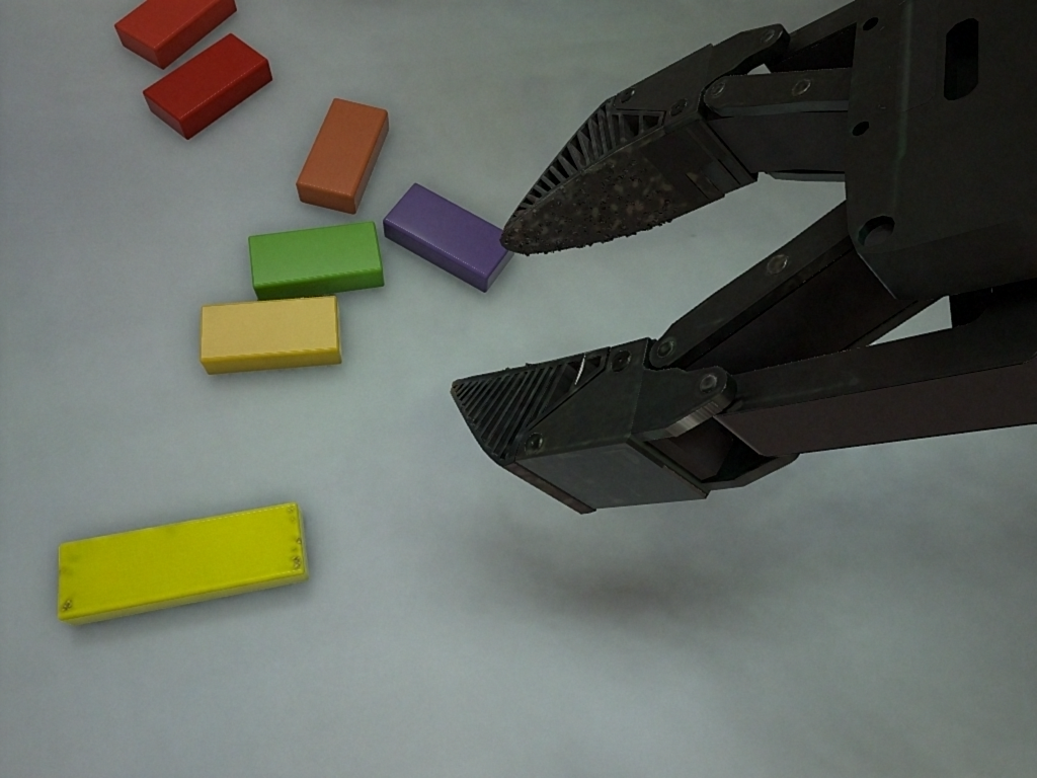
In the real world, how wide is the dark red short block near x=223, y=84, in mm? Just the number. 33
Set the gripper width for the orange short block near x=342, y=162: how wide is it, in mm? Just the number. 32
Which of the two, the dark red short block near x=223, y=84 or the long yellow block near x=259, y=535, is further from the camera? dark red short block
